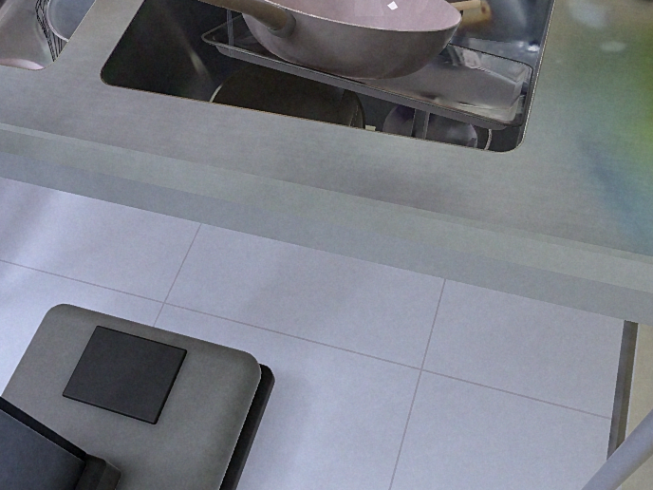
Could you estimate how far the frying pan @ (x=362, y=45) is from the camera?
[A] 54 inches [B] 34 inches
B
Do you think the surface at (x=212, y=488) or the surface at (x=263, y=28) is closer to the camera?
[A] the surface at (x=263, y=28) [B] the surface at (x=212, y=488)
A
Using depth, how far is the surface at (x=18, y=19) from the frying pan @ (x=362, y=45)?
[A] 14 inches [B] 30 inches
B
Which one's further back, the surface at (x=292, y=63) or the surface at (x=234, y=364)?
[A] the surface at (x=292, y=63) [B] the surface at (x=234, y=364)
B
